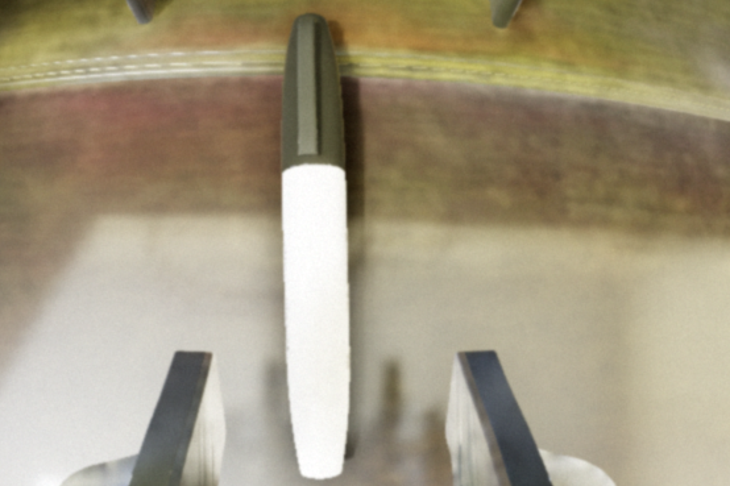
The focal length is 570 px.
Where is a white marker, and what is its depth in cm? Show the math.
Pixel: (323, 387)
Opposite edges: (313, 164), (320, 477)
Size in the image = √((320 − 313)² + (477 − 164)²) = 313 px
Real size ≈ 8.5 cm
Distance from the camera = focal length × real size / size in the image = 570 × 8.5 / 313 = 15.5 cm
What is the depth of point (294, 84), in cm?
15.6
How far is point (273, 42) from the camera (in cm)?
17.4
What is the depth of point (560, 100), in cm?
17.5
